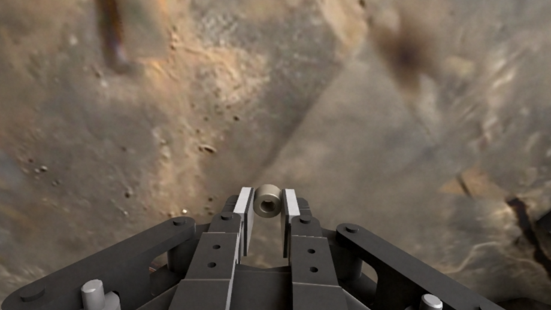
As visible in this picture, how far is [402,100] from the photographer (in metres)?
0.170

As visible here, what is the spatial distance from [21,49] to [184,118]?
0.328ft

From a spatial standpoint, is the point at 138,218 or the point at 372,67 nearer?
the point at 372,67

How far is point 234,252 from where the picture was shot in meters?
0.082

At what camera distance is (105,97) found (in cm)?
17.0

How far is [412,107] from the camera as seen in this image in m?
0.172

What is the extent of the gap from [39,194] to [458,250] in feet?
1.089

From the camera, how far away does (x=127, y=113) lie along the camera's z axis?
175mm

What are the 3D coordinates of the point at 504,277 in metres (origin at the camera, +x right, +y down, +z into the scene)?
(0.195, 0.105, 0.236)

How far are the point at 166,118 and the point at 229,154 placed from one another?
47mm

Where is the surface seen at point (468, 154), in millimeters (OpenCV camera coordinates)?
(129, 0, 186)

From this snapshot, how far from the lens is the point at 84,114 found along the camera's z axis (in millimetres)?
175

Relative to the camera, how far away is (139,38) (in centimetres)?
15.5

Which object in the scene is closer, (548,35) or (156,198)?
(548,35)

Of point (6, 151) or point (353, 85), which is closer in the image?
point (353, 85)

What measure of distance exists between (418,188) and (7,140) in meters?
0.290

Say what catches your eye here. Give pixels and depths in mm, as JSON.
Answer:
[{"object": "metal spacer", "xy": [274, 208], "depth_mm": 153}]

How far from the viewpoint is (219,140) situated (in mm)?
182
